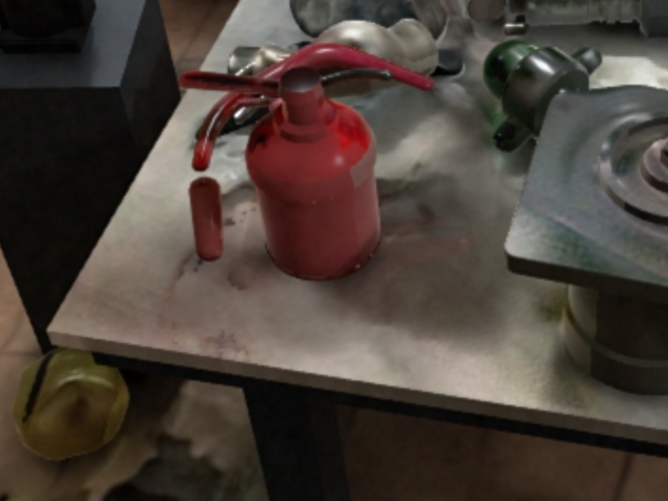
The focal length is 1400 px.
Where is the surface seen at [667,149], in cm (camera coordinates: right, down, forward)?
(18.7, -5.7, 77.6)

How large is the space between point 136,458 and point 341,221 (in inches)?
17.18

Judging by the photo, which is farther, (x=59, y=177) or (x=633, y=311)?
(x=59, y=177)

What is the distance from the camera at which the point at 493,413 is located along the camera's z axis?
0.824 metres

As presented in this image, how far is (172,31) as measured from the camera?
170.5 centimetres

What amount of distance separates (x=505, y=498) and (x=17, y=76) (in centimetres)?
50.3

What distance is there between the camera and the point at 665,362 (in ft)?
2.569

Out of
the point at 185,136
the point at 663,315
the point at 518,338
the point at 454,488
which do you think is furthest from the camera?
the point at 454,488

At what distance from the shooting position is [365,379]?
0.838 m

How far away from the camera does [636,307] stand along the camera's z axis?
2.479 feet

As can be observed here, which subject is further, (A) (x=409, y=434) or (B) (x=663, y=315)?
(A) (x=409, y=434)

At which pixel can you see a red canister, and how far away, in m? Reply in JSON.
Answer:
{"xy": [317, 215], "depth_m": 0.855}

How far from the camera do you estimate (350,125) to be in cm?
85.0

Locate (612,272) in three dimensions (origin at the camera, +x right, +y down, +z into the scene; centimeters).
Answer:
(14.9, 1.2, 74.0)

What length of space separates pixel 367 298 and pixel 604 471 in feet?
1.112

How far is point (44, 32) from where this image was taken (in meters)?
1.081

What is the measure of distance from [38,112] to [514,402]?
468 mm

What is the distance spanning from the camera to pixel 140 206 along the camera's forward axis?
3.156 feet
